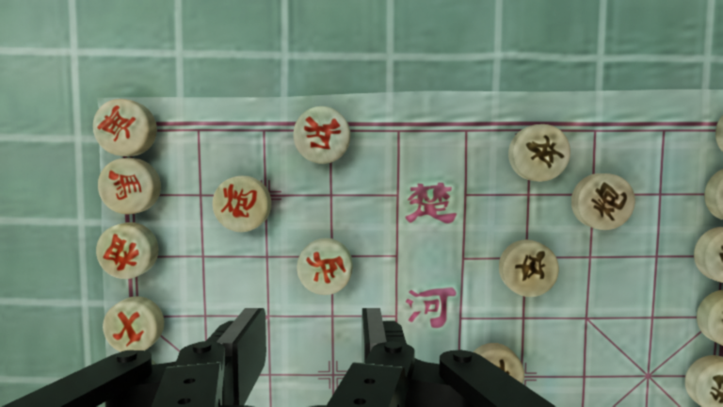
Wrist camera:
Depth of the xiangqi disc at x=316, y=134 from the viewer? Give it in meters. 0.209 m
What is the depth value of the xiangqi advisor at x=142, y=332? Give it in meters. 0.218 m
What's the camera depth reading for the xiangqi soldier at x=324, y=257? Give it in meters. 0.214 m
The xiangqi horse at x=136, y=183 — depth? Give it in meters. 0.212 m
Where along the depth axis is the xiangqi elephant at x=123, y=242, counting from the camera? Give it in meters. 0.214 m
the xiangqi chariot at x=118, y=121 further than 0.1 m from cam yes
How far does the xiangqi soldier at x=324, y=257 sit from the spot at x=609, y=284? Give it in meters. 0.135 m
